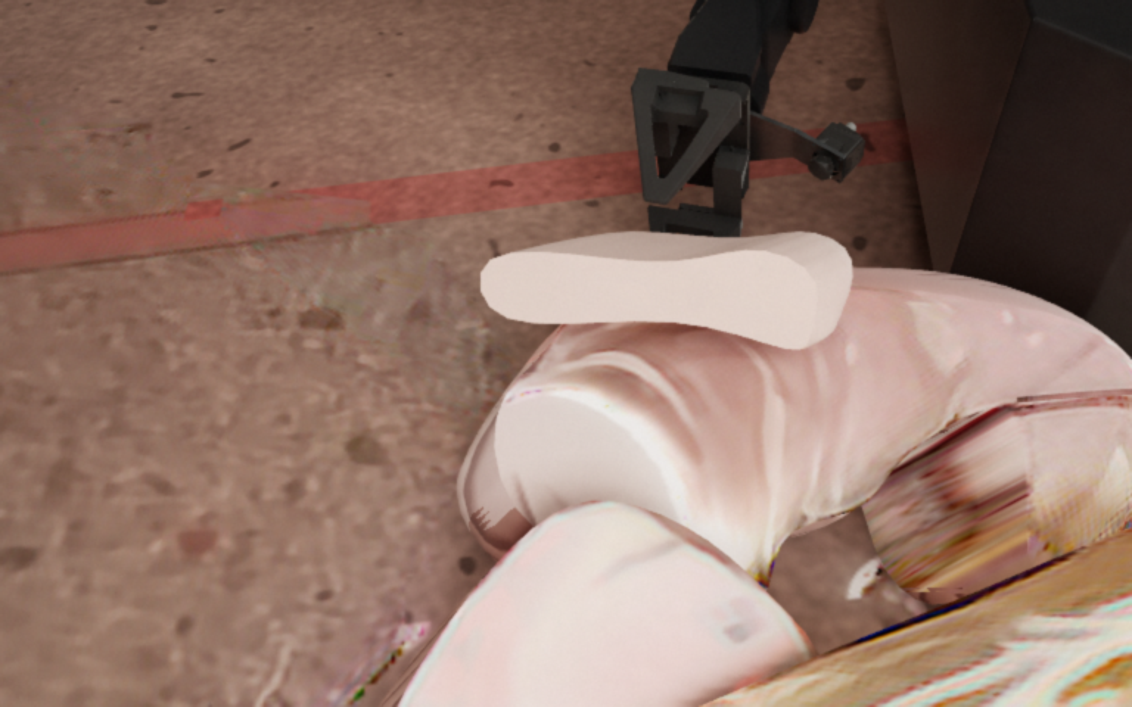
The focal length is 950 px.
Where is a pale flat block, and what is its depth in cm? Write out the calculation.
Pixel: (702, 271)
Edge pixels: (480, 290), (850, 290)
Span in pixels = 850 - 480 = 370 px
Actual span: about 19.3 cm
Distance from the camera = focal length * actual span / span in pixels = 950 * 19.3 / 370 = 49.6 cm
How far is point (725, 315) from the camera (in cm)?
46.0
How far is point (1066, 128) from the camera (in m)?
0.505
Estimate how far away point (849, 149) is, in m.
0.606
